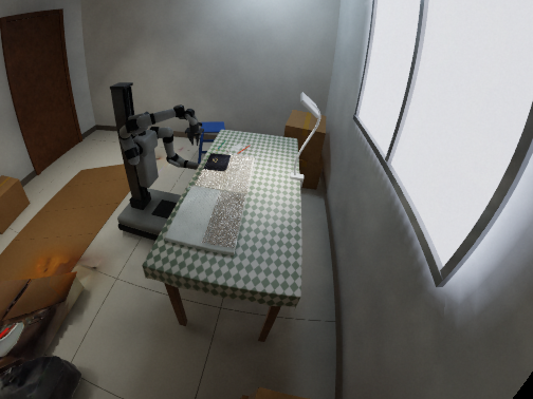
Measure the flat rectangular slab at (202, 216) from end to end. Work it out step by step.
Real size ≈ 31.6 cm
Edge pixels: (177, 211), (240, 225)
Size in pixels = √((240 - 177)² + (225 - 211)²) = 65 px
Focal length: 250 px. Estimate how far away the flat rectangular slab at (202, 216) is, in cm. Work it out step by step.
Depth = focal length × real size / size in pixels = 250 × 31.6 / 65 = 121.5 cm
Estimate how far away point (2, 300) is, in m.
1.003
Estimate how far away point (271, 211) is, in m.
1.258
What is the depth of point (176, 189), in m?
2.551
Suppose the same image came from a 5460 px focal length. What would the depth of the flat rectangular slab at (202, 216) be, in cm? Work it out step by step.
Depth = focal length × real size / size in pixels = 5460 × 31.6 / 65 = 2654.4 cm
